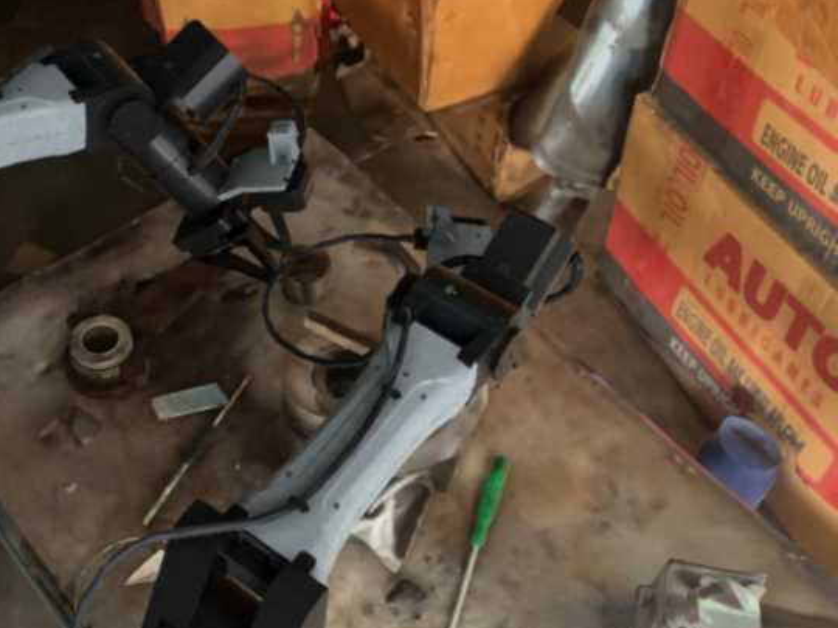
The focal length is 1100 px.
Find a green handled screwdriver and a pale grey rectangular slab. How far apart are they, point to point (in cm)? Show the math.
Green handled screwdriver: pixel (483, 523), depth ≈ 110.9 cm
Pale grey rectangular slab: pixel (196, 403), depth ≈ 118.9 cm
Gap across the image ≈ 32.1 cm
Depth gap = 118.9 − 110.9 = 8.0 cm
Distance = √(gap across the image² + depth gap²) = √(32.1² + 8.0²) = 33.1 cm
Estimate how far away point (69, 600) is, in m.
1.06
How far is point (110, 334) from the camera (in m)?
1.20
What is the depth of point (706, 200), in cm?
152.8
